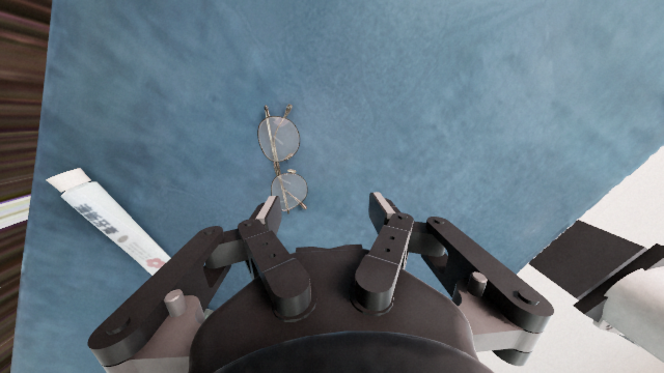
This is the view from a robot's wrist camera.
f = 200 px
1. Give me the range from the camera to the glasses at column 276, row 143. Answer in cm. Tell me briefly.
That's 23.2 centimetres.
2. Out of the white toothpaste tube at column 91, row 193 and the point at column 497, row 313, which one is the farther away? Tell me briefly.
The white toothpaste tube at column 91, row 193 is more distant.
3. Of the point at column 211, row 262 and the point at column 259, row 32, which sits deeper in the scene? Tell me briefly.
The point at column 259, row 32, it's more distant.
4. Which lies at a shorter distance from the camera: the point at column 575, row 233 or the point at column 494, row 41? Tell me briefly.
The point at column 494, row 41 is closer.
